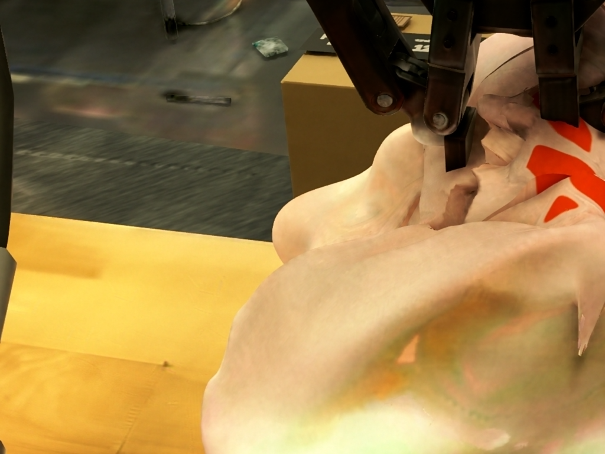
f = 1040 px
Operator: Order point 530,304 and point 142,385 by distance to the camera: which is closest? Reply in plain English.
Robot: Point 530,304 and point 142,385 differ in depth, and the closer of them is point 530,304.
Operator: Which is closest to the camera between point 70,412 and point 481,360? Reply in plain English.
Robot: In the comparison between point 70,412 and point 481,360, the closer to the camera is point 481,360.
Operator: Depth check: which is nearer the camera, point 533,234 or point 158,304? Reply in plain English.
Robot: Between point 533,234 and point 158,304, the one closer to the camera is point 533,234.
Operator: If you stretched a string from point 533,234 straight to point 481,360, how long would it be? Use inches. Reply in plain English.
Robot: As the crow flies, point 533,234 to point 481,360 is 1.7 inches.
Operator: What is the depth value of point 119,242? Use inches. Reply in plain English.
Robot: Relative to the camera, point 119,242 sits at a depth of 31.2 inches.
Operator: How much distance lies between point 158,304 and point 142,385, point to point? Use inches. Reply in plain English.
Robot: The straight-line distance between point 158,304 and point 142,385 is 3.2 inches.
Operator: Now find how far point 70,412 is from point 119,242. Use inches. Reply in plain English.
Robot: The segment joining point 119,242 and point 70,412 has a length of 7.1 inches.
